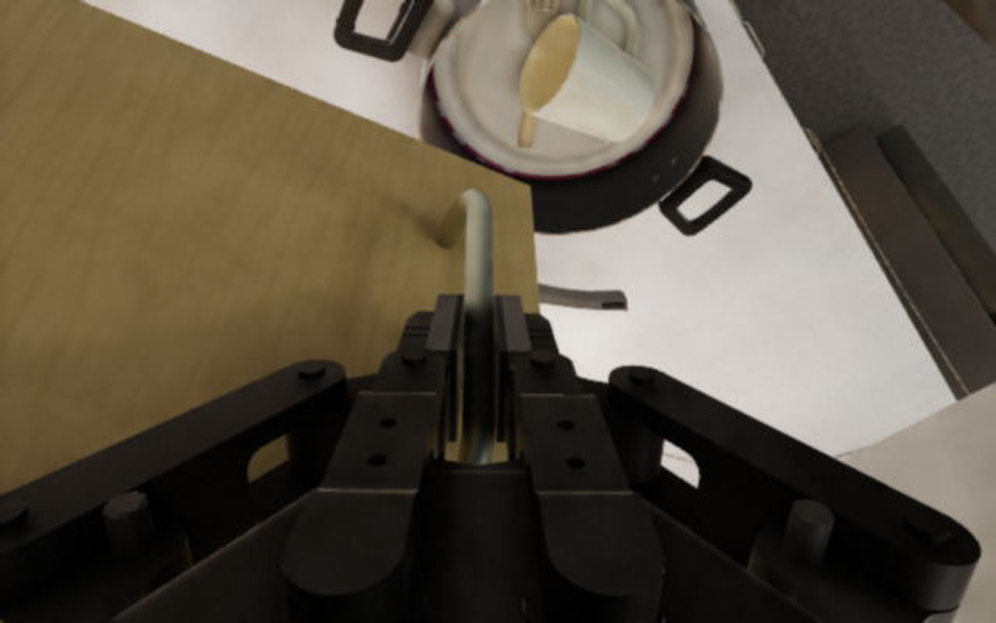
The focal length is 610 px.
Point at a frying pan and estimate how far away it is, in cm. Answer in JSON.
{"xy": [598, 296], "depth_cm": 72.2}
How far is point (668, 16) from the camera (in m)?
0.508
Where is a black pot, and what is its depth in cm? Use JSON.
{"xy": [682, 139], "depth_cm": 55.2}
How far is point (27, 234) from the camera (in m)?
0.144
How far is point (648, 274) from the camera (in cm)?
79.3
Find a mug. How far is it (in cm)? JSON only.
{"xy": [607, 106], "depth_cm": 47.7}
